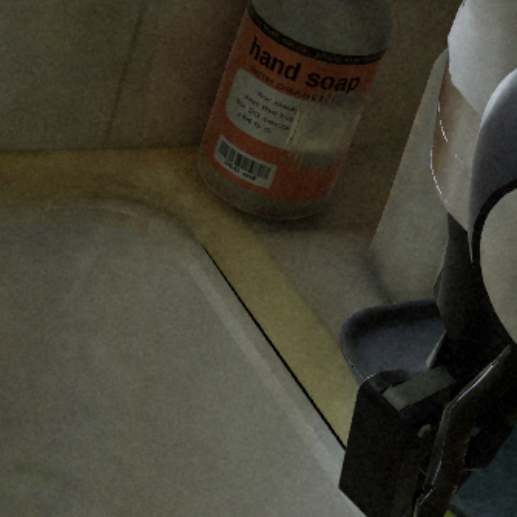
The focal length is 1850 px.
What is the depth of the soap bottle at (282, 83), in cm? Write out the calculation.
Actual size ≈ 7.2 cm
Edge pixels: (227, 63), (361, 113)
Size in the image = √((361 − 227)² + (113 − 63)²) = 143 px
Distance = focal length × actual size ÷ size in the image = 1850 × 7.2 ÷ 143 = 93.1 cm
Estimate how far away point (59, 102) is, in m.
0.934
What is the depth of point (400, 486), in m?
0.639
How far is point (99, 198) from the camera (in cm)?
97.1
